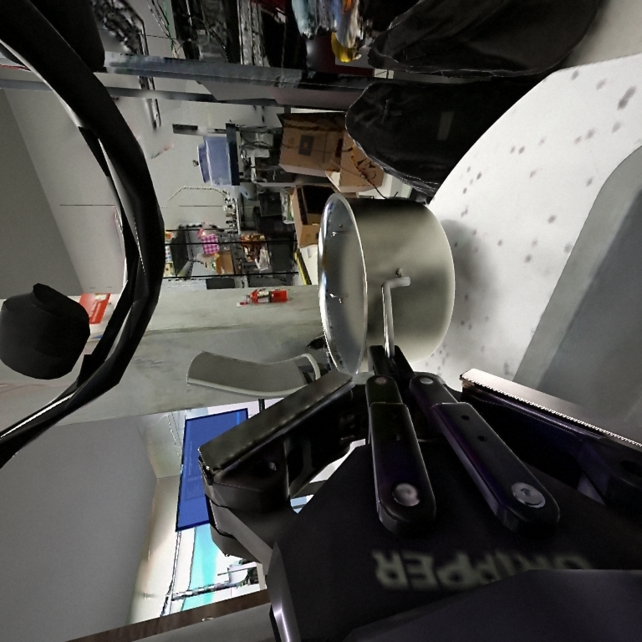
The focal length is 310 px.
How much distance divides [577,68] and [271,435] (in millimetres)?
201

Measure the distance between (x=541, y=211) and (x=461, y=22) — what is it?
0.641m

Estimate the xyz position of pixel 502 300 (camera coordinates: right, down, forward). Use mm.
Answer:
(111, -13, 189)

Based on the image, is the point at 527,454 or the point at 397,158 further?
the point at 397,158

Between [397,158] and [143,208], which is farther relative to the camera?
[397,158]

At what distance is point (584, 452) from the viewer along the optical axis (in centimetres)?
8.6

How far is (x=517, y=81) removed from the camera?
71.3cm

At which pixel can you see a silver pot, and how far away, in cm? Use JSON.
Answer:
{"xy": [360, 251], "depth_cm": 16.2}

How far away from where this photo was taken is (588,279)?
13.9 cm

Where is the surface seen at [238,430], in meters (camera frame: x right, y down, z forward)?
(-0.023, 0.031, 0.088)

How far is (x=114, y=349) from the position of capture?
7.4 cm

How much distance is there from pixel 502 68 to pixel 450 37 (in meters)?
0.125

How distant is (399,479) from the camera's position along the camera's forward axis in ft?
0.227

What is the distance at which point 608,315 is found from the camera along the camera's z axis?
14.9 cm

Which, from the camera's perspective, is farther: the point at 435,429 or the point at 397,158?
the point at 397,158

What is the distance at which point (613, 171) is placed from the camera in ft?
0.414

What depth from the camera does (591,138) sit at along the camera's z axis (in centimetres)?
13.5
